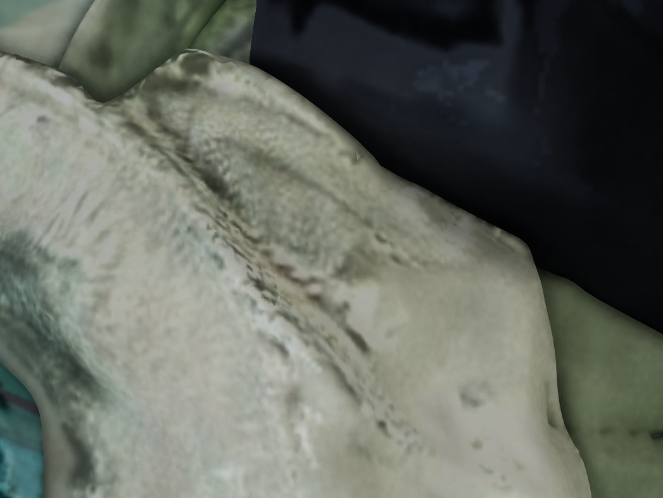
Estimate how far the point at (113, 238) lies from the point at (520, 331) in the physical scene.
~6.6 in
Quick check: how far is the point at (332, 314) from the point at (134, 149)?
Around 4.2 in.
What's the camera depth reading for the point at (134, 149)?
21.0 in, roughly.
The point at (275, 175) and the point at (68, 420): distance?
I'd say 5.1 in.
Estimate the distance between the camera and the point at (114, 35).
22.4 in from the camera.
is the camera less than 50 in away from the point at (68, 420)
Yep.
